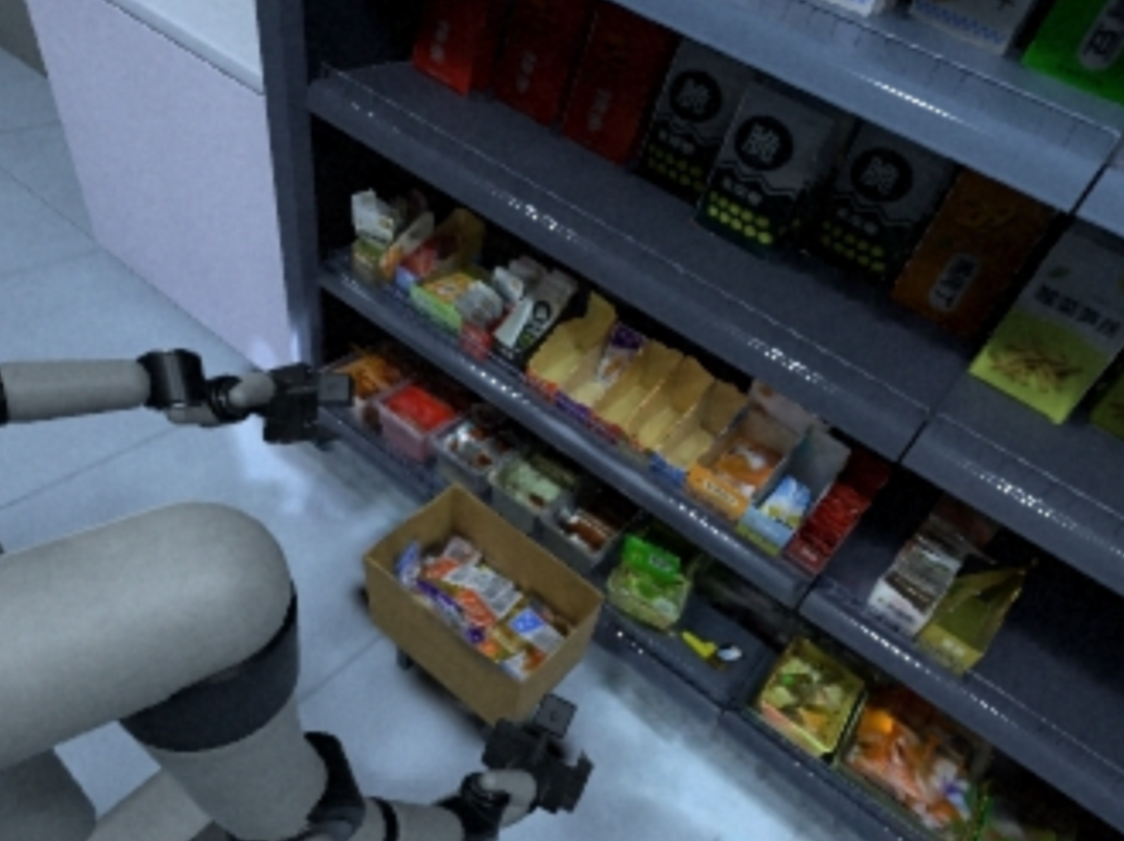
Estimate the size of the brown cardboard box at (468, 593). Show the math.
Real size: about 41.8 cm
Edge pixels: (394, 530), (566, 676)
Size in the image = sqrt((566 - 394)^2 + (676 - 530)^2) = 226 px
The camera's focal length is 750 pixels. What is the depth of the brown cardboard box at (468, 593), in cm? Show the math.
Distance = focal length * real size / size in the image = 750 * 41.8 / 226 = 138.7 cm
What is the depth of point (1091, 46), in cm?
93.6
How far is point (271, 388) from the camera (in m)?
0.92
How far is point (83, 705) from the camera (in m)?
0.30
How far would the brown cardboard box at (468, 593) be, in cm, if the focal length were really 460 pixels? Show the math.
Distance = focal length * real size / size in the image = 460 * 41.8 / 226 = 85.1 cm
